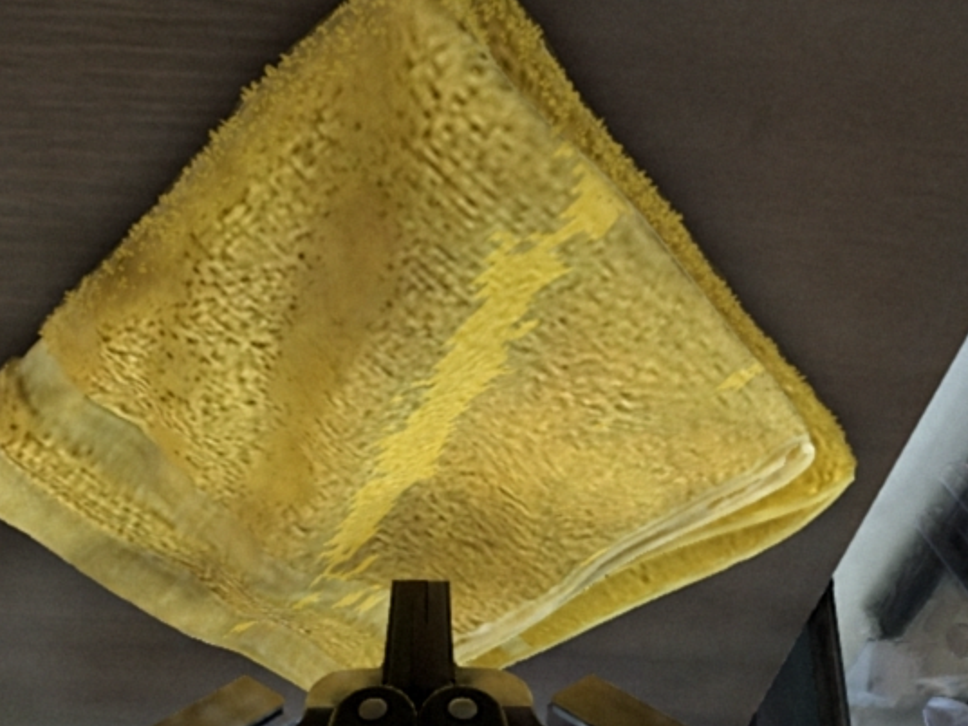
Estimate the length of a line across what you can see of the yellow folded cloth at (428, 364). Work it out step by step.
Actual size ≈ 17.5 cm
Opposite edges: (121, 596), (659, 191)
Size in the image = √((659 − 121)² + (596 − 191)²) = 673 px
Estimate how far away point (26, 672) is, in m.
0.267
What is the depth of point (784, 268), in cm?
17.4
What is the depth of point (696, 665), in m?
0.263
